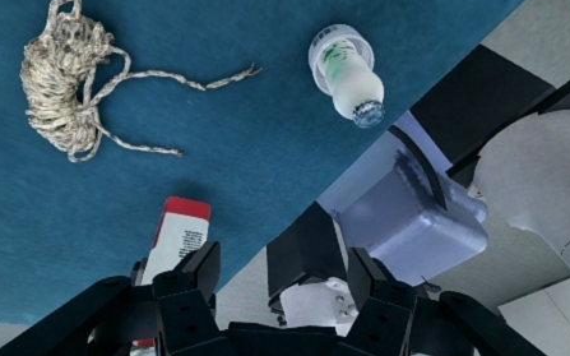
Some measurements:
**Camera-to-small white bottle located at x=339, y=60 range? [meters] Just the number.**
0.229

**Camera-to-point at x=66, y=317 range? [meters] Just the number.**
0.078

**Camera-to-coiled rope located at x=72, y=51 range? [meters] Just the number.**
0.224

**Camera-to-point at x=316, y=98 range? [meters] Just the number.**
0.319

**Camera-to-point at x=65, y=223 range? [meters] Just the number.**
0.431

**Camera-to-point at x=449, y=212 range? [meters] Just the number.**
0.494

